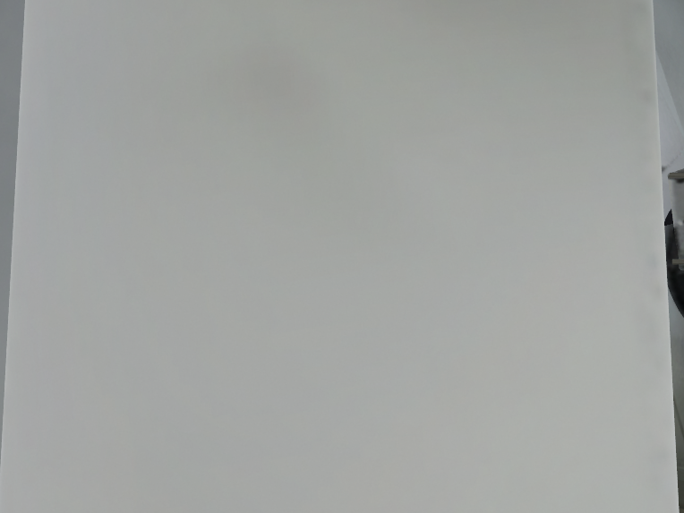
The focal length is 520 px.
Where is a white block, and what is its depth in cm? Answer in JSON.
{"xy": [418, 479], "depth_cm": 7.2}
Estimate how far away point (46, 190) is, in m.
0.075
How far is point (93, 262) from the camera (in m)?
0.074
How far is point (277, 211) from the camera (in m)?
0.075
